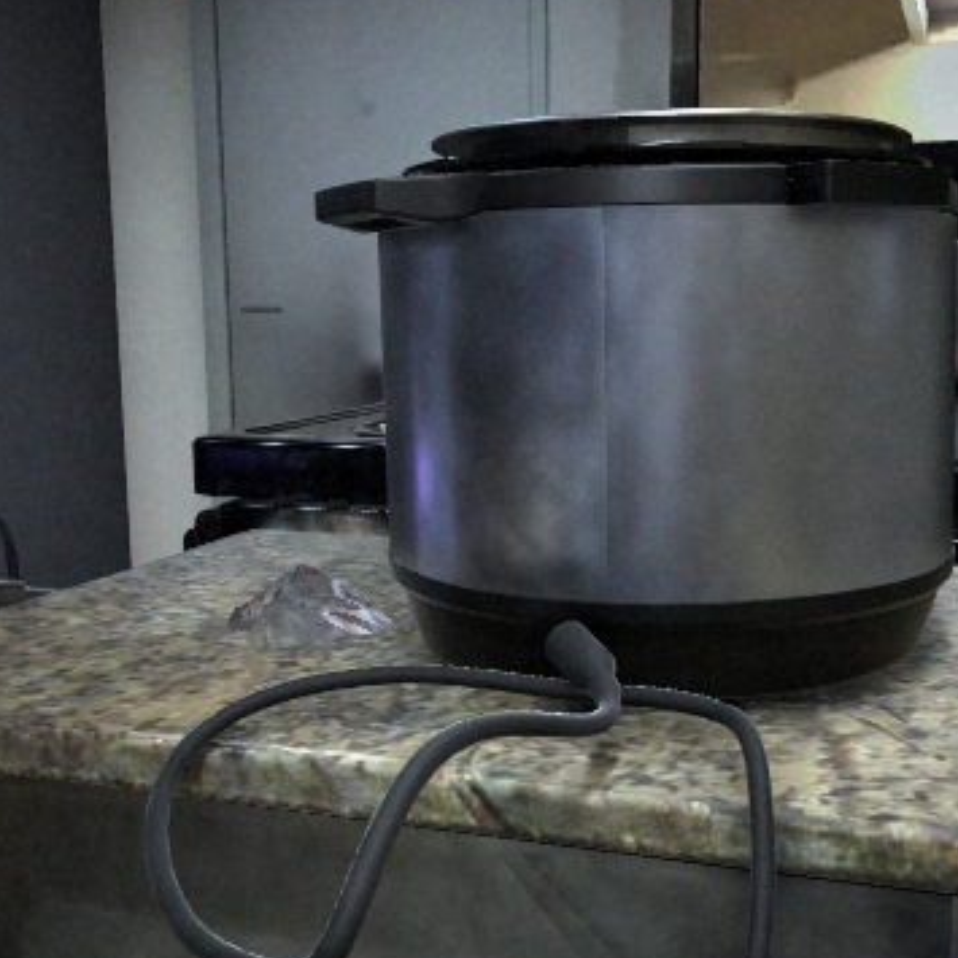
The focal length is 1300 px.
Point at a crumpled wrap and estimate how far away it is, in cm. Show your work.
Pixel: (325, 600)
Edges: (229, 617), (363, 594)
Size in pixels = √((363 − 229)² + (617 − 594)²) = 136 px
Actual size ≈ 6.2 cm
Distance = focal length × actual size / size in pixels = 1300 × 6.2 / 136 = 59.3 cm
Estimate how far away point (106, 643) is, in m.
0.569
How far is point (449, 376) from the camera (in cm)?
46.8
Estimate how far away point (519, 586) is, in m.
0.459
